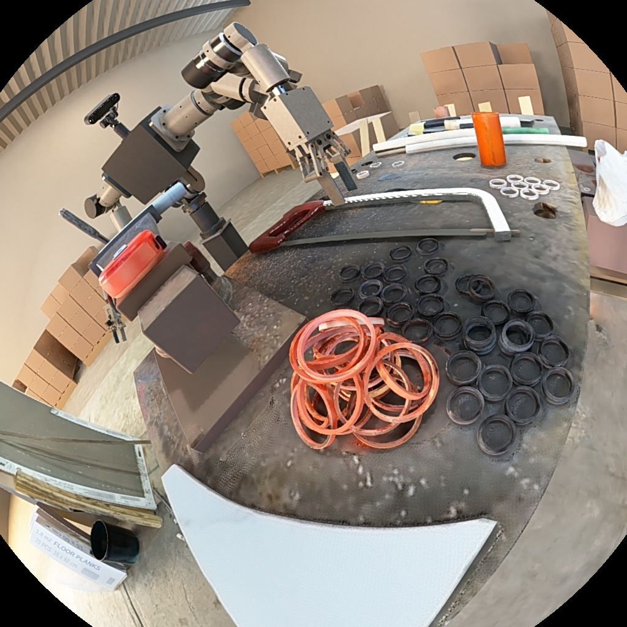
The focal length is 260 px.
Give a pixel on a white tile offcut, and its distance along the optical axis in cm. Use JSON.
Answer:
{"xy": [353, 580], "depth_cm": 9.2}

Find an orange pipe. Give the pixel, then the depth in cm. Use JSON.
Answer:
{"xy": [490, 152], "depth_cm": 30.6}

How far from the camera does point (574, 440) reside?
0.500 meters

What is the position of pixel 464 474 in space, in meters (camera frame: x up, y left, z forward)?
(-0.094, -0.088, 0.116)

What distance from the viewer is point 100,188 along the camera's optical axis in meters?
0.814

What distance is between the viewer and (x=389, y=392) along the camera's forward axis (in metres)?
0.177

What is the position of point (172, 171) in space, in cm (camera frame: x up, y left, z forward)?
(52.1, 51.6, 77.4)

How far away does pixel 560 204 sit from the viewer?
20.4cm

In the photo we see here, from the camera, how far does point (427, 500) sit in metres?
0.116

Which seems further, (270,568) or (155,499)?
(155,499)

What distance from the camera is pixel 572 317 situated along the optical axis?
134 mm

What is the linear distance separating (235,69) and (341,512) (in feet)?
1.891

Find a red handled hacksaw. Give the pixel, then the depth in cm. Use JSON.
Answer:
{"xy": [266, 242], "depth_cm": 41.8}

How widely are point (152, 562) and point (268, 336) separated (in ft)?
5.279

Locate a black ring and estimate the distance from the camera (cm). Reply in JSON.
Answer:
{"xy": [492, 417], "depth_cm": 12.5}

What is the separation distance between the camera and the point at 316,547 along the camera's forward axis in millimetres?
114

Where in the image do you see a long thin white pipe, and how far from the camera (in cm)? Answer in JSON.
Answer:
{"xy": [522, 141], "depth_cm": 32.9}

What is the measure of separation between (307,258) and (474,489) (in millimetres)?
320

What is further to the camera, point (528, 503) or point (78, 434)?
point (78, 434)

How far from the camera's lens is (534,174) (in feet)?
0.856

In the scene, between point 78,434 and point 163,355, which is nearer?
point 163,355

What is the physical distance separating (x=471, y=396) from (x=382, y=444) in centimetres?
6.6
